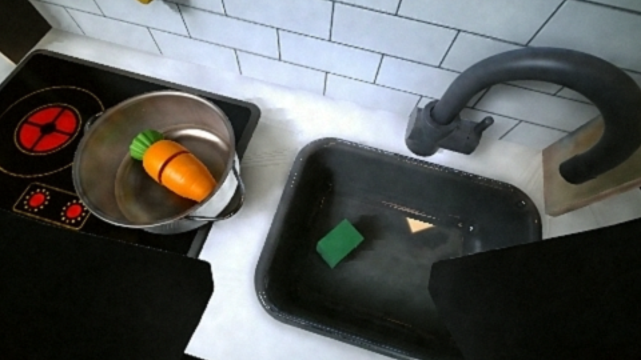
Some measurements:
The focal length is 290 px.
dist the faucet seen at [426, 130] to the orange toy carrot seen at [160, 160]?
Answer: Roughly 23.2 centimetres.
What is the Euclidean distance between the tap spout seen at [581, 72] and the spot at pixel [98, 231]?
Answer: About 37.0 centimetres.
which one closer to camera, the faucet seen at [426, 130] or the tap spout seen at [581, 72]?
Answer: Going with the tap spout.
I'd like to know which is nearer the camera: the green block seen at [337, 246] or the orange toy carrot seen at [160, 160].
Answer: The nearer one is the orange toy carrot.
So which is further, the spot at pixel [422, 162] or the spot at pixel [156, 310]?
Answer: It would be the spot at pixel [422, 162].
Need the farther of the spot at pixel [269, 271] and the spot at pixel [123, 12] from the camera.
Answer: Looks like the spot at pixel [123, 12].
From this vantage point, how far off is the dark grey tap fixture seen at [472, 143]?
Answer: About 26.9 centimetres.
